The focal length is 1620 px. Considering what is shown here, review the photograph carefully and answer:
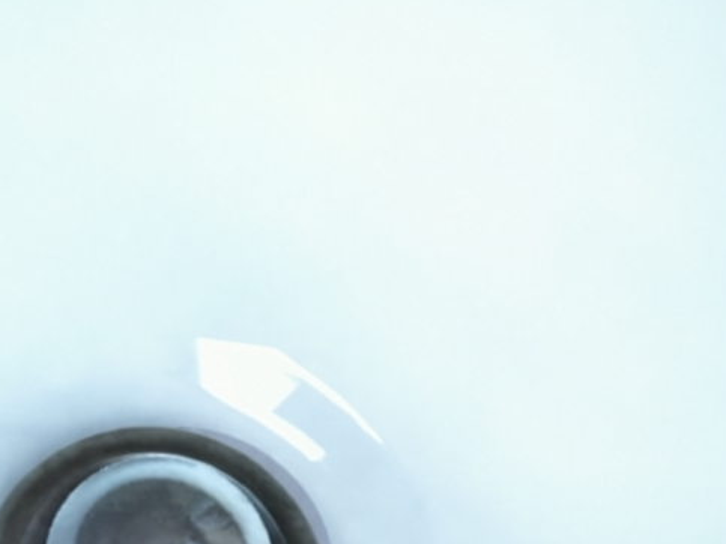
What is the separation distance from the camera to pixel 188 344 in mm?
273

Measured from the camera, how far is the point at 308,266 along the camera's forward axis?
27.8cm

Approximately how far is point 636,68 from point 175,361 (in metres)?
0.096

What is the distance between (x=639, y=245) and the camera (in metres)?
0.280

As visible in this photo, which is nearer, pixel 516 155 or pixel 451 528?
pixel 451 528

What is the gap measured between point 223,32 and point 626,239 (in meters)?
0.080

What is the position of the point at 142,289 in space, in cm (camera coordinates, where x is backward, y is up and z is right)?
(-27.5, -0.3, -3.8)

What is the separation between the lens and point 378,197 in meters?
0.283

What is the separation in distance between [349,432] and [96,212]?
0.190ft

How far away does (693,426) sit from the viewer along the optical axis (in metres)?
0.268

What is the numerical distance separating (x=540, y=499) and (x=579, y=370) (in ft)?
0.077

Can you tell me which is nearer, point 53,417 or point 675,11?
point 53,417

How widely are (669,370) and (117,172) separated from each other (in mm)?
100

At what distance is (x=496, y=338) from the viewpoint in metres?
0.274

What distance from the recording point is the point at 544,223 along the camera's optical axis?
0.282m

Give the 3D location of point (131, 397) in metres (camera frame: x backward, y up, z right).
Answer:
(-0.269, -0.021, -0.039)

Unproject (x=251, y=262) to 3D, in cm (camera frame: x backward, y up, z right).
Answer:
(-27.8, 0.2, -1.9)

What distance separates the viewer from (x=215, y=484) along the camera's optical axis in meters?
0.250

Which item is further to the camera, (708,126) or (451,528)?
(708,126)

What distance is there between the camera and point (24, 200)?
27.6cm

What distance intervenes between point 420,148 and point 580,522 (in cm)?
7.1
